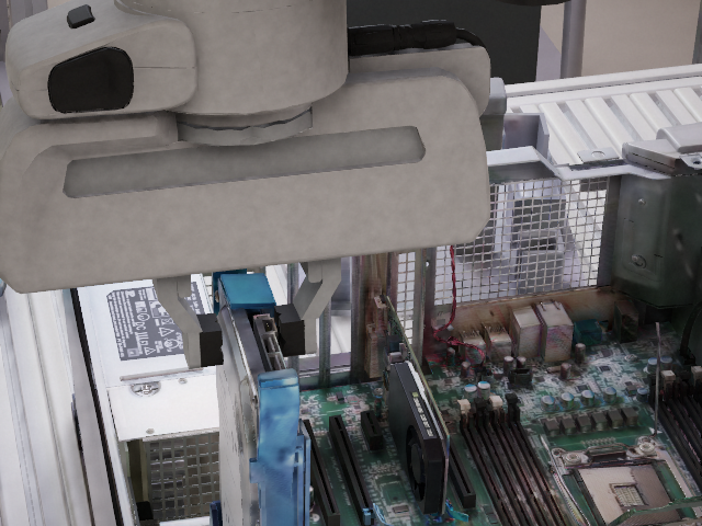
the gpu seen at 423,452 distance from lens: 103.9 centimetres
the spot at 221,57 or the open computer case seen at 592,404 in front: the spot at 221,57
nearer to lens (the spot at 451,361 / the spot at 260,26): the spot at 260,26
